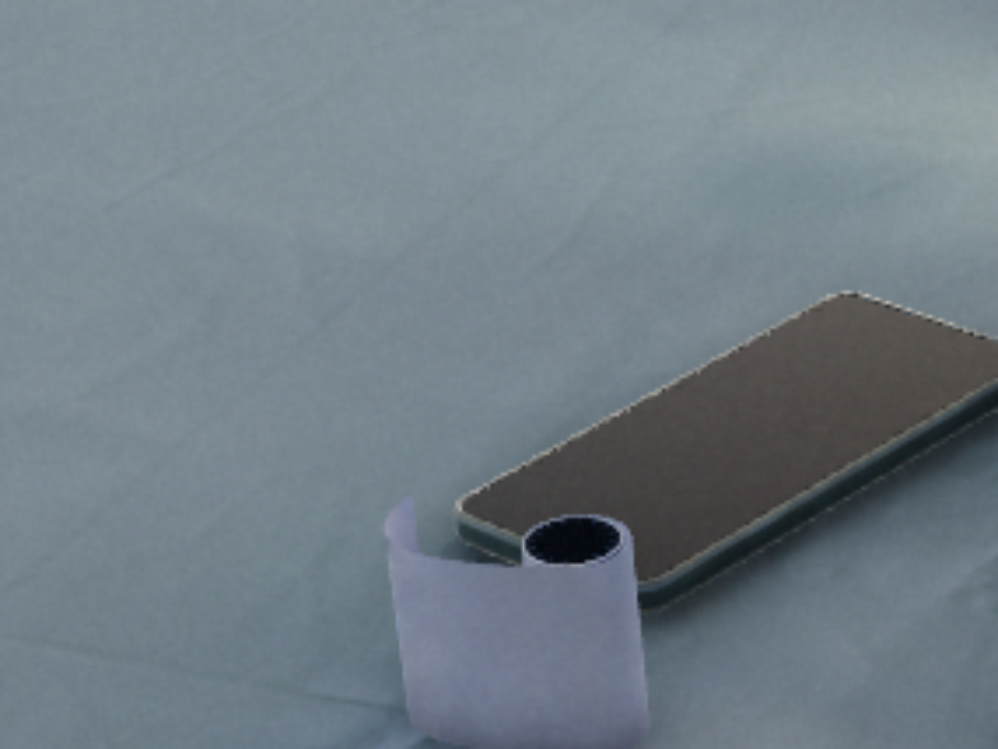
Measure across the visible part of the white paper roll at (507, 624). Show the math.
Actual span ≈ 6.3 cm
Opposite edges: (399, 635), (636, 612)
Apparent span = √((636 − 399)² + (635 − 612)²) = 238 px
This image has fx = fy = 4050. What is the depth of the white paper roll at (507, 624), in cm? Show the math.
Depth = focal length × actual span / apparent span = 4050 × 6.3 / 238 = 107.2 cm
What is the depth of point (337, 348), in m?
1.247
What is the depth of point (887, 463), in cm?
114.0
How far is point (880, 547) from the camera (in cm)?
111.2
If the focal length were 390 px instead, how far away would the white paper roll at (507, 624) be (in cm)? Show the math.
Depth = focal length × actual span / apparent span = 390 × 6.3 / 238 = 10.3 cm
